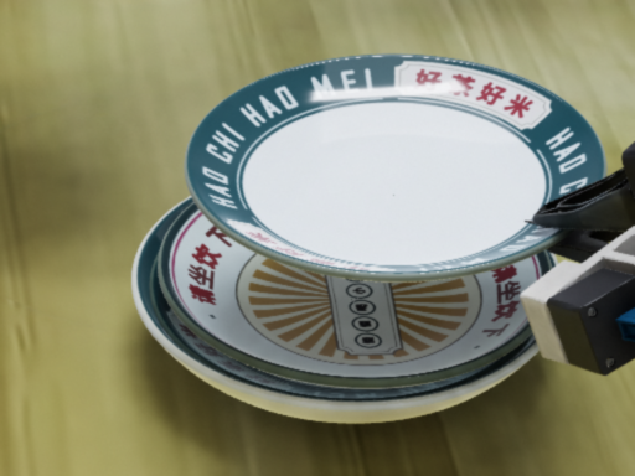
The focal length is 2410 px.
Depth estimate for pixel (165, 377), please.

Approximately 1146 mm

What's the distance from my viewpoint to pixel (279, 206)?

Approximately 1072 mm

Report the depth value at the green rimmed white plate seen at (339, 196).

Approximately 1082 mm

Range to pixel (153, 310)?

Approximately 1127 mm

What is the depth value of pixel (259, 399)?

Approximately 1072 mm

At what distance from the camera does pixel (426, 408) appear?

Approximately 1073 mm

